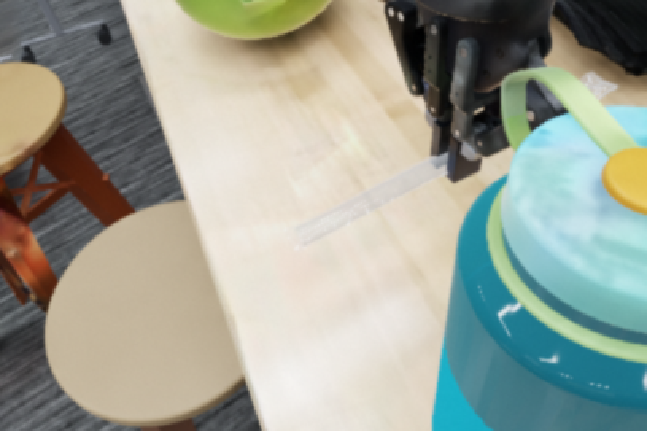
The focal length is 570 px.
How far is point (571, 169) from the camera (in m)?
0.157
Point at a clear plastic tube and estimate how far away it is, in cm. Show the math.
Location: (317, 229)
Edges: (289, 241), (446, 163)
Size in the image = √((446 − 289)² + (241 − 163)²) = 175 px
Physical size ≈ 11.0 cm
Distance from the camera = focal length × physical size ÷ size in the image = 570 × 11.0 ÷ 175 = 35.8 cm
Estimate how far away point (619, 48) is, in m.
0.463
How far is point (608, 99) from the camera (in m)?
0.461
